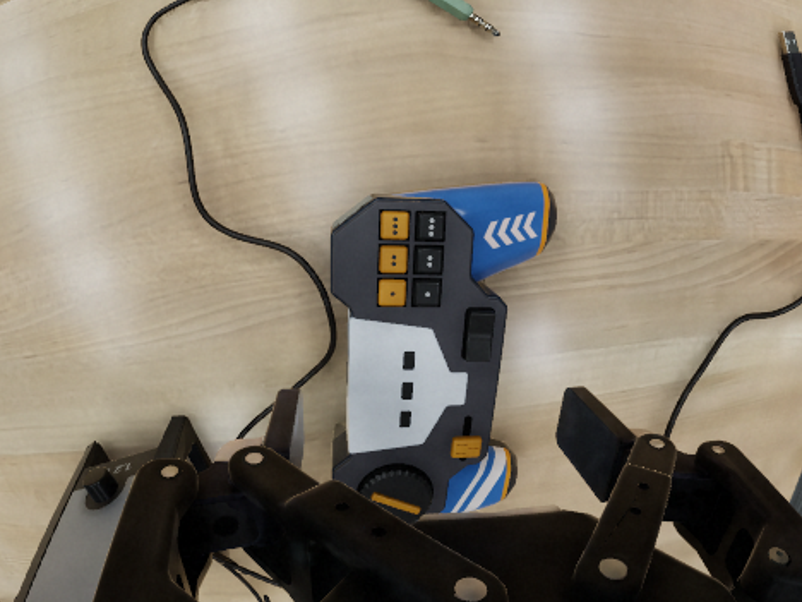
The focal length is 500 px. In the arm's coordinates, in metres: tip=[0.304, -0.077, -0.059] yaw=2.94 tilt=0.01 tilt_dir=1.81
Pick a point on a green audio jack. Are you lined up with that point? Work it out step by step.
Green audio jack: at (456, 11)
Spot straight below the gripper: (423, 377)
Offset right in the image: about 0.014 m
Offset up in the image: about 0.141 m
Image right, in the arm's axes = (cos(yaw), sin(yaw)) = (cos(2.94), sin(2.94)) = (-0.980, 0.200)
Image up, in the arm's axes = (-sin(yaw), cos(yaw)) = (-0.200, -0.980)
Move = offset right * image right + offset up * image up = 0.014 * (-0.980, 0.200) + 0.141 * (-0.200, -0.980) = (-0.042, -0.135) m
Target = tip + move = (0.304, -0.077) + (-0.042, -0.135) = (0.262, -0.212) m
Distance to move = sqrt((-0.042)^2 + (-0.135)^2) = 0.141 m
Lined up (within 0.02 m)? 0.141 >= 0.02, so no
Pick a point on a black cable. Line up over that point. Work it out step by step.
Black cable: at (329, 316)
Spot straight below the gripper: (423, 377)
Offset right in the image: about -0.035 m
Offset up in the image: about 0.014 m
Image right, in the arm's axes = (cos(yaw), sin(yaw)) = (cos(2.94), sin(2.94)) = (-0.980, 0.200)
Image up, in the arm's axes = (-sin(yaw), cos(yaw)) = (-0.200, -0.980)
Move = offset right * image right + offset up * image up = -0.035 * (-0.980, 0.200) + 0.014 * (-0.200, -0.980) = (0.032, -0.021) m
Target = tip + move = (0.304, -0.077) + (0.032, -0.021) = (0.336, -0.098) m
Distance to move = sqrt(0.032^2 + (-0.021)^2) = 0.038 m
Lined up to begin with (within 0.02 m)? 0.038 >= 0.02, so no
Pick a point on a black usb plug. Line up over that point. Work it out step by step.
Black usb plug: at (789, 47)
Spot straight below the gripper: (423, 377)
Offset right in the image: about 0.208 m
Offset up in the image: about 0.173 m
Image right, in the arm's axes = (cos(yaw), sin(yaw)) = (cos(2.94), sin(2.94)) = (-0.980, 0.200)
Image up, in the arm's axes = (-sin(yaw), cos(yaw)) = (-0.200, -0.980)
Move = offset right * image right + offset up * image up = 0.208 * (-0.980, 0.200) + 0.173 * (-0.200, -0.980) = (-0.238, -0.128) m
Target = tip + move = (0.304, -0.077) + (-0.238, -0.128) = (0.066, -0.205) m
Distance to move = sqrt((-0.238)^2 + (-0.128)^2) = 0.270 m
Lined up to begin with (within 0.02 m)? 0.270 >= 0.02, so no
